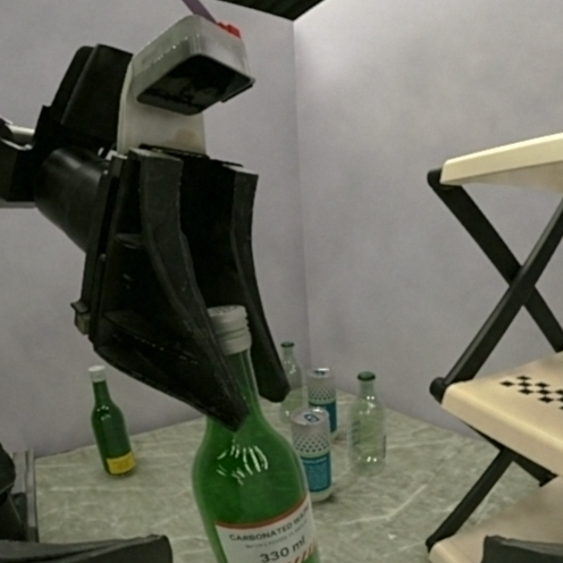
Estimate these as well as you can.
1. How far away from the viewer does the clear glass bottle at (372,439) sit? Use a full sentence.
The depth of the clear glass bottle at (372,439) is 52.8 cm.
2. What's the as-the-crow-flies distance from the clear glass bottle at (372,439) to the spot at (255,307)? Use a full sentence.
Going straight from the clear glass bottle at (372,439) to the spot at (255,307) covers 42.8 cm.
3. Next: the spot at (182,514) or the spot at (446,535), which is closer to the camera? Use a full sentence.
Of the spot at (182,514) and the spot at (446,535), the shallower in depth is the spot at (446,535).
4. In the actual world, the spot at (446,535) is how far from the spot at (154,409)? Use a full sentence.
A straight line from the spot at (446,535) to the spot at (154,409) would be 63.4 cm long.
5. please estimate depth for the spot at (143,7)
Use a full sentence.
In this image, the depth of the spot at (143,7) is roughly 70.5 cm.
